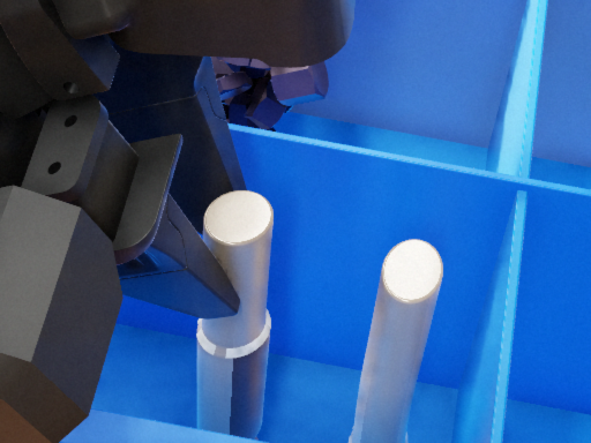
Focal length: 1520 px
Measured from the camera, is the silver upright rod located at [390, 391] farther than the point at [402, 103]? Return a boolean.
False
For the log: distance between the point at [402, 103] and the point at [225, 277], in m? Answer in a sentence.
Between the point at [402, 103] and the point at [225, 277], the distance is 0.200 meters.
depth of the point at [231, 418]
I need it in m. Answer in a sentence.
In this image, the depth of the point at [231, 418] is roughly 0.424 meters.
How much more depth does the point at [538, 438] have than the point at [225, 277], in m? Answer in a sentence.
Depth-wise, the point at [538, 438] exceeds the point at [225, 277] by 0.126 meters.
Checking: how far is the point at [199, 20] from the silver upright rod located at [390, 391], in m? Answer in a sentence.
The silver upright rod located at [390, 391] lies at a distance from the point at [199, 20] of about 0.149 meters.
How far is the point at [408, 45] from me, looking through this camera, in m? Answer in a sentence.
From the viewpoint of this photo, the point at [408, 45] is 0.526 meters away.
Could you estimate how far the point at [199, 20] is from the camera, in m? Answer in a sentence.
From where the picture was taken, the point at [199, 20] is about 0.277 meters away.
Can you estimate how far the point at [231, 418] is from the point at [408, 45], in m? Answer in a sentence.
The 3D distance between the point at [408, 45] and the point at [231, 418] comes to 0.164 meters.
